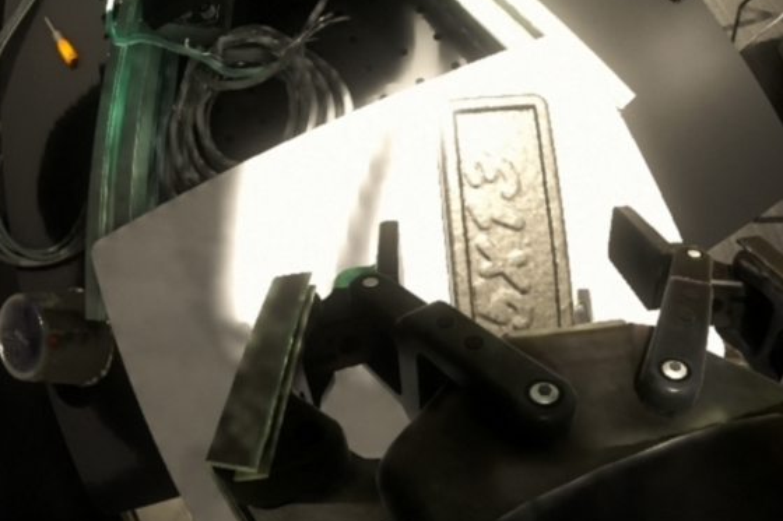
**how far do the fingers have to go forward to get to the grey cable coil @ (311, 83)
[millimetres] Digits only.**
119

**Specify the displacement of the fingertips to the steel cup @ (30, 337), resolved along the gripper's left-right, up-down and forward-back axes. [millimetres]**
left: 275, then down: 81, then forward: 25

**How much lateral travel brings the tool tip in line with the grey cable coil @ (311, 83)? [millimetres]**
left: 89

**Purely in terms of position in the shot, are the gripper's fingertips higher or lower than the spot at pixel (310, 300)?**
higher

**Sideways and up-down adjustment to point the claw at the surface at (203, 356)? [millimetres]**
left: 142, then down: 79

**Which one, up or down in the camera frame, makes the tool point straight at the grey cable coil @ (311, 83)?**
up

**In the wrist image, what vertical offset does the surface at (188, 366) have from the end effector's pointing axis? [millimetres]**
down: 84

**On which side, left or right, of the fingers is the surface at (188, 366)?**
left

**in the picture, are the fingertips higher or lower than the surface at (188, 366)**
higher

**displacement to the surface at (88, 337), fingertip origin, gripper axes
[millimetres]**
left: 250, then down: 100, then forward: 54

